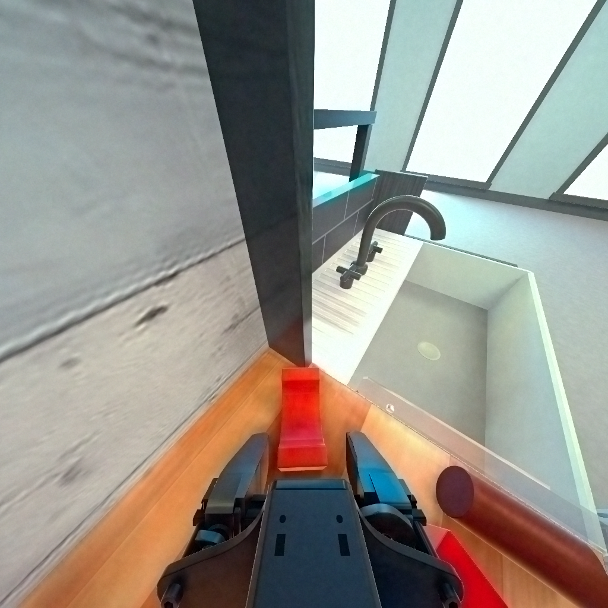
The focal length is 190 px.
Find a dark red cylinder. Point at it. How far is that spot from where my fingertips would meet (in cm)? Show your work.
Where the fingertips would meet: pixel (307, 442), depth ≈ 12.9 cm
Dark red cylinder: pixel (484, 510), depth ≈ 10.0 cm
Forward = object depth - fingertip depth = 10.0 - 12.9 = -2.9 cm
Right of the fingertips ≈ 9.4 cm
Down from the fingertips ≈ 1.6 cm
Straight-line distance = √(forward² + right² + down²) = √((-2.9)² + 9.4² + 1.6²) = 10.0 cm
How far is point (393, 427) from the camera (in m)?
0.15
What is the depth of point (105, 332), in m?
0.07
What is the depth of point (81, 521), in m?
0.10
